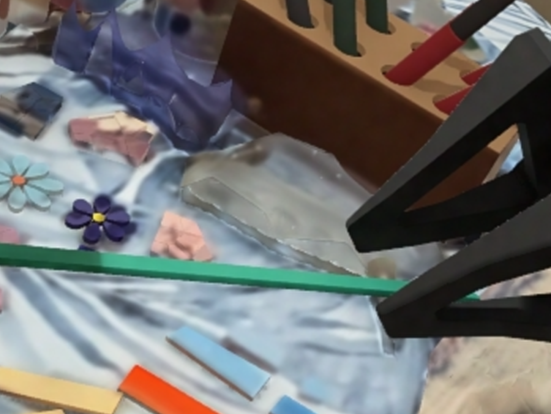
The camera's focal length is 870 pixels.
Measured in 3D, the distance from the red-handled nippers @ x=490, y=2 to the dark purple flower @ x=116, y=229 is 9.1 in.
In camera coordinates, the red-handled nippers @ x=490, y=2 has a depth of 18.6 in.
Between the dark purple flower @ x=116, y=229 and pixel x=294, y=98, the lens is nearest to the dark purple flower @ x=116, y=229.
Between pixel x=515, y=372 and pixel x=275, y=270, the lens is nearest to pixel x=275, y=270.
